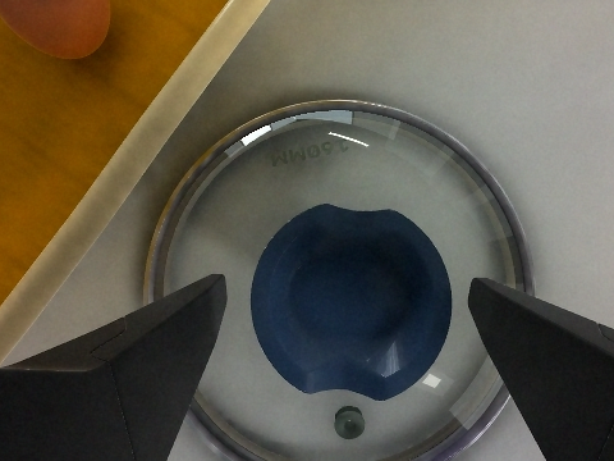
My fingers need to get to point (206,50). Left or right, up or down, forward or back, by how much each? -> Left 1.6 inches, up 2.8 inches, forward 0.3 inches.
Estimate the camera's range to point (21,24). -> 4.8 inches.
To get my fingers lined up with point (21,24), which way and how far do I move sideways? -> Left 4.7 inches.
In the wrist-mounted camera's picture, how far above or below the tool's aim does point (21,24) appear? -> Up 3.3 inches.
